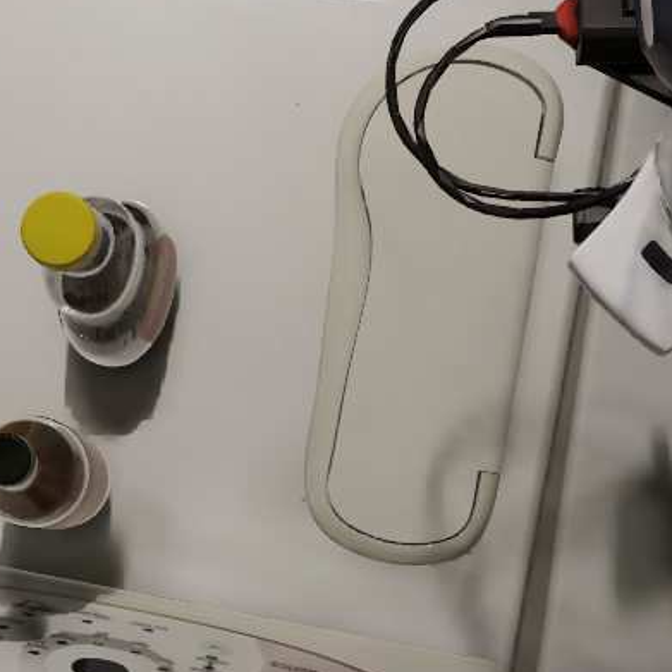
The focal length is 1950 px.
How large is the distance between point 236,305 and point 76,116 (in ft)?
0.528

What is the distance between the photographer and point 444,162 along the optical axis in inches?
48.21

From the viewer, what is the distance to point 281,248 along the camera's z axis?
4.053 feet

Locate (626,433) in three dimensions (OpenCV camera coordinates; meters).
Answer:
(0.181, 0.061, 1.222)

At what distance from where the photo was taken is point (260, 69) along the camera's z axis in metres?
1.249

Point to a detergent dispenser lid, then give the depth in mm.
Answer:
[427, 415], 1209 mm

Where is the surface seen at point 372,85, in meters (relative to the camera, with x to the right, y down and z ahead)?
(0.023, -0.160, 1.241)

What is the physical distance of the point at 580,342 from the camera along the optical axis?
1238 mm

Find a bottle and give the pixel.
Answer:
(128, 286)

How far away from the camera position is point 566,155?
1.236m

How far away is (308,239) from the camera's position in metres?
1.235

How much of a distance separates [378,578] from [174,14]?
1.259 ft

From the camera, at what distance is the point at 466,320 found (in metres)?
1.215

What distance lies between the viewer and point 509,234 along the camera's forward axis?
48.10 inches

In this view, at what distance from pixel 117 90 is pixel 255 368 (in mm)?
201

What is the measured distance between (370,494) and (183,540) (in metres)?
0.122
